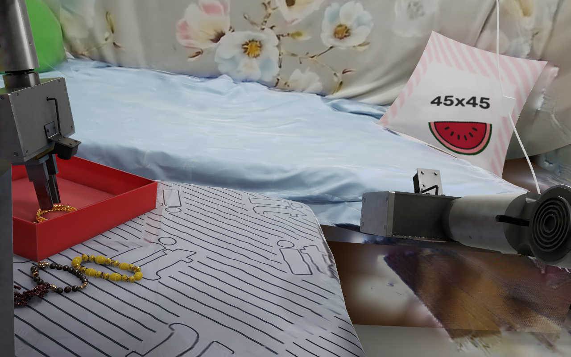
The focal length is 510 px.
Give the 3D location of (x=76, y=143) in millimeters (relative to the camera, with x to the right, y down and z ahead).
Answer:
(-282, -47, 681)

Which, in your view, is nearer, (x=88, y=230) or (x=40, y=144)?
(x=40, y=144)

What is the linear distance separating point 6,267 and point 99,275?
38.2cm

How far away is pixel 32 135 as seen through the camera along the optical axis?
631 mm

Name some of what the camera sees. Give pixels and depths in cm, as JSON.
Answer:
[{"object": "dark red bead strand", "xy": [29, 293], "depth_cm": 54.2}, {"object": "dark brown bead bracelet", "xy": [60, 291], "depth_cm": 57.9}, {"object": "yellow oval bead bracelet", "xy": [97, 259], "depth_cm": 65.0}]

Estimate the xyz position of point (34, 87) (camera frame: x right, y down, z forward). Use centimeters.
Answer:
(-31.9, -11.5, 64.3)

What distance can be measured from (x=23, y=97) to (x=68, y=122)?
119mm

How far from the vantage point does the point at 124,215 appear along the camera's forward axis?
774mm

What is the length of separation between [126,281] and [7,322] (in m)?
0.364

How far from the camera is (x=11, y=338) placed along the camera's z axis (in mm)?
278

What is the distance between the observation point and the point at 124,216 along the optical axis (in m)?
0.774

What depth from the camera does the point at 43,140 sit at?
0.659m

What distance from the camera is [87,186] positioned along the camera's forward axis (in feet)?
2.922

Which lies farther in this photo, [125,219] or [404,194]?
[125,219]

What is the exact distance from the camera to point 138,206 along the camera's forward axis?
802 mm

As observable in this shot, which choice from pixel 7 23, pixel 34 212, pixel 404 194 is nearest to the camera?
pixel 404 194

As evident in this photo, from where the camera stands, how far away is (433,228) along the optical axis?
485 mm

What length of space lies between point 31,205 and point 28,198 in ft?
0.094
